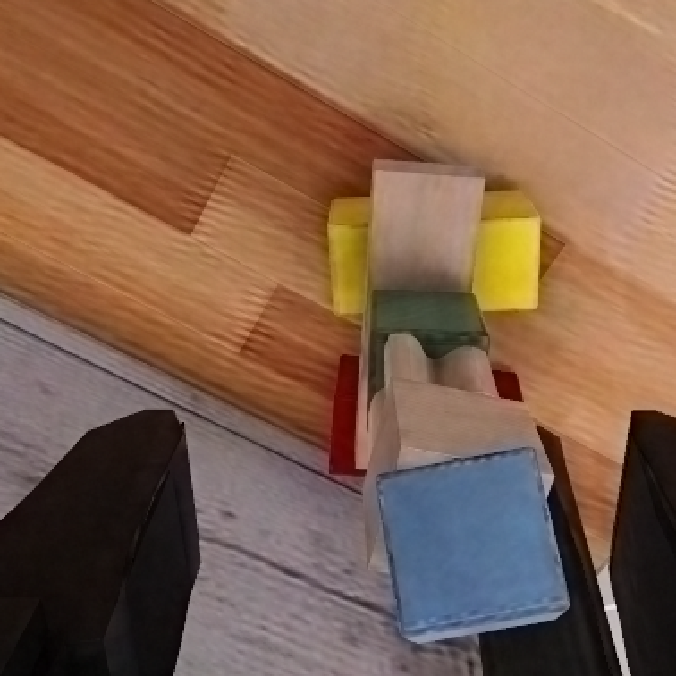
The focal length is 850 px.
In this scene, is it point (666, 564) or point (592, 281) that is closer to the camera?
point (666, 564)

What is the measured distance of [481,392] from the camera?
180 mm

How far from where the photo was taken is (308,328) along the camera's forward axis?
0.284 m

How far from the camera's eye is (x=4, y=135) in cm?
26.2

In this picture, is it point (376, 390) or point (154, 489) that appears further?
point (376, 390)

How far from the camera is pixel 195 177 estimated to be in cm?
26.4

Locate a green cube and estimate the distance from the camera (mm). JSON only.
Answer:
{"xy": [430, 324], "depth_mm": 206}

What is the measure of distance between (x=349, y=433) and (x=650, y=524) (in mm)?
179

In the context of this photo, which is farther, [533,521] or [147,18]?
[147,18]

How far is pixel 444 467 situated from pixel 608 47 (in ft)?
0.492

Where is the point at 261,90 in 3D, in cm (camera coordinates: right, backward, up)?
(-2.2, -25.1, 7.3)

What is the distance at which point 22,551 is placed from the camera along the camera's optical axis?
82 millimetres

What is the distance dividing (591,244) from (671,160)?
0.113 feet

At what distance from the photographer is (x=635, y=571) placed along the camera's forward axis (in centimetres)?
9.4

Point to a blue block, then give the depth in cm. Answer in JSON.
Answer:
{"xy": [489, 549], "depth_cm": 14.6}

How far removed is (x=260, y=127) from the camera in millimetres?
256

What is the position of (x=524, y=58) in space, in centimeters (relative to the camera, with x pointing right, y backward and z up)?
(5.4, -24.2, 8.1)

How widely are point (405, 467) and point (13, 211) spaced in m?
0.175

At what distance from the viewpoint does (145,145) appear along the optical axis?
0.855 feet

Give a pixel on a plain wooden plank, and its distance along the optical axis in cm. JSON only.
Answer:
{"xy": [405, 210], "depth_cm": 21.9}
